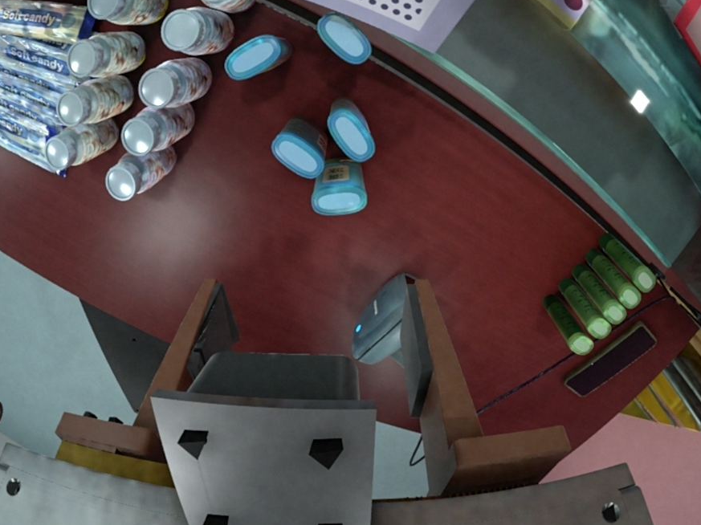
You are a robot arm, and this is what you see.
> how far away is the spot at (267,450) from the camera in this shot
0.04 m.
> Is the blue mint tin located at (247,57) farther from the camera than the black phone located at (582,375), or is it the other way around?
The black phone.
> What's the spatial distance between the blue mint tin located at (247,57) and the black phone located at (582,375)?
0.58 m.
> what depth is the green mint tin located at (627,294) at
0.33 m.
